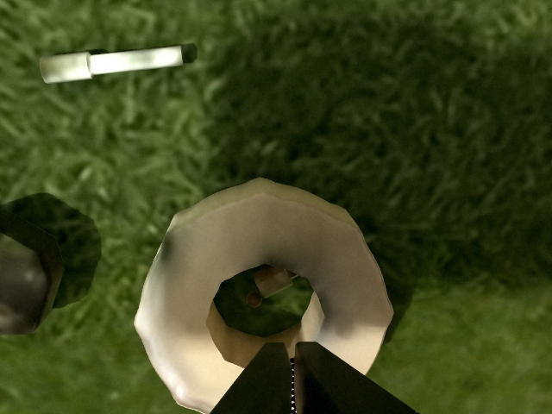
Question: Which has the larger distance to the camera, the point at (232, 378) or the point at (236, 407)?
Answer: the point at (232, 378)

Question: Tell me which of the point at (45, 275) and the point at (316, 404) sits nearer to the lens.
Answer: the point at (316, 404)

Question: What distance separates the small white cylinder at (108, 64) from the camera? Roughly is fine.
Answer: 12 cm

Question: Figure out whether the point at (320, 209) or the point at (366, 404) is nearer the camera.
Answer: the point at (366, 404)

